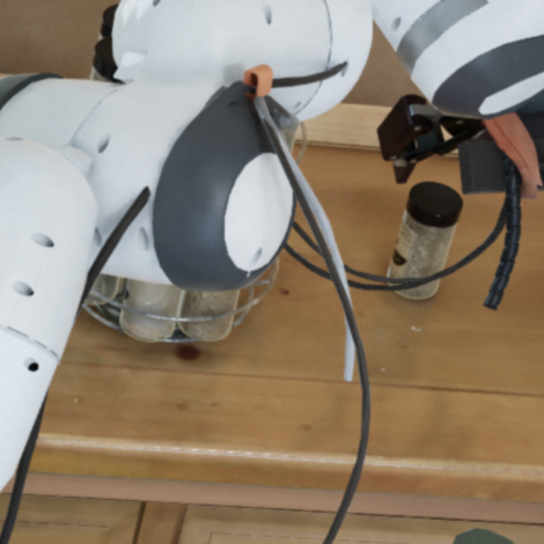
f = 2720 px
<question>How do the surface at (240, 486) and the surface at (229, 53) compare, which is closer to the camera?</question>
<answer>the surface at (229, 53)</answer>
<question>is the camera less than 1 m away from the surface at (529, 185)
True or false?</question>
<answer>false</answer>
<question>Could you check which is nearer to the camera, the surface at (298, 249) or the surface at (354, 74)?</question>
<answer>the surface at (354, 74)</answer>
